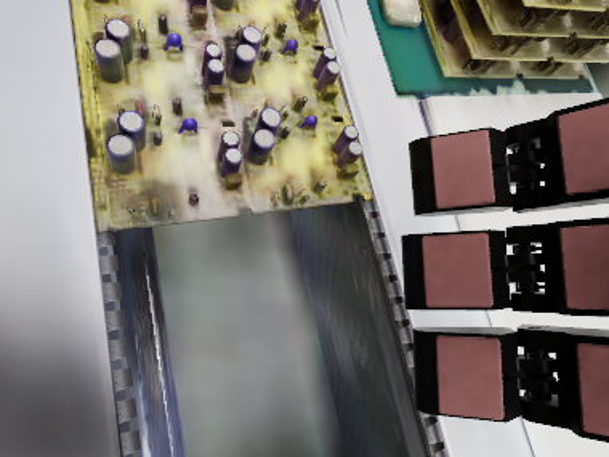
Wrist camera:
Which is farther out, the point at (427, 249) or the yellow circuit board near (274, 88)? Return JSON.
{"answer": "yellow circuit board near (274, 88)"}

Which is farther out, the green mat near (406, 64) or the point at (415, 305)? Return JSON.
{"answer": "green mat near (406, 64)"}

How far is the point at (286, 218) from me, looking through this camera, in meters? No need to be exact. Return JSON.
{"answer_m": 0.36}

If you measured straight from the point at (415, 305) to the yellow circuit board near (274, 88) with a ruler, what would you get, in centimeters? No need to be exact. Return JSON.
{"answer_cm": 16}

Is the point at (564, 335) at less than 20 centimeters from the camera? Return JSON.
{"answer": true}

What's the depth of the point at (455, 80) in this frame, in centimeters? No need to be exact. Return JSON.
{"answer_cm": 29}

